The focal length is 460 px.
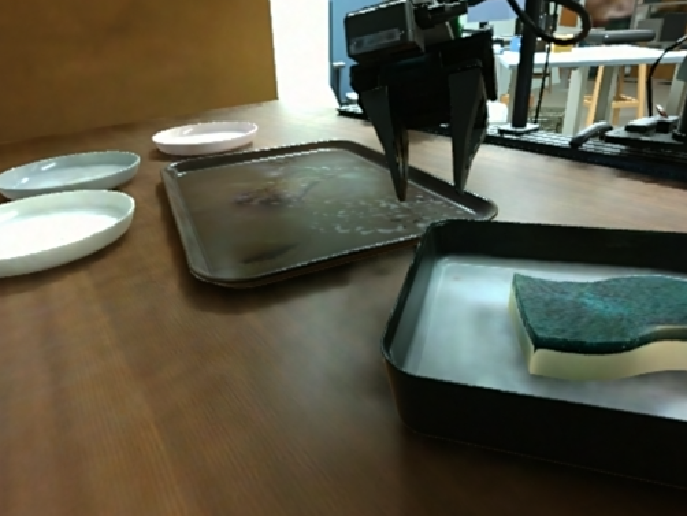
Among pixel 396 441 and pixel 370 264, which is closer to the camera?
pixel 396 441

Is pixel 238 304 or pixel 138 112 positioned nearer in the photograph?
pixel 238 304

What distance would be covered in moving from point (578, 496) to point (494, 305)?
12.8 centimetres

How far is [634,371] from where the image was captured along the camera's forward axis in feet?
0.78

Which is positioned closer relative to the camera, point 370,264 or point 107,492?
point 107,492

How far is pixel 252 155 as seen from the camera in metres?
0.70

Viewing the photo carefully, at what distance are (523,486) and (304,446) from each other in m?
0.10

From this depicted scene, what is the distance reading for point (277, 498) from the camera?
0.20 meters

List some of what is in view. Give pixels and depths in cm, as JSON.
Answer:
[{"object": "white plate", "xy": [227, 136], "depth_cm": 87.6}]

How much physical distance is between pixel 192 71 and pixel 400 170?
3.336 feet

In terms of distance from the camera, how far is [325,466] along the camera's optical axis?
0.21 m

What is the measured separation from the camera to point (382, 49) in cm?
26.2

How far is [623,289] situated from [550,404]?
12.4 centimetres

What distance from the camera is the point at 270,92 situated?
50.97 inches

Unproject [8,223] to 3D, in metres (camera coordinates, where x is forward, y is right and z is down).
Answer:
(0.509, -0.376, -0.039)

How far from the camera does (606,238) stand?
322mm

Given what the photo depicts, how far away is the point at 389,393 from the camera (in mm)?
253

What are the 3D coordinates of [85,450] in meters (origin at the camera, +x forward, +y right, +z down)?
(0.229, -0.129, 0.096)
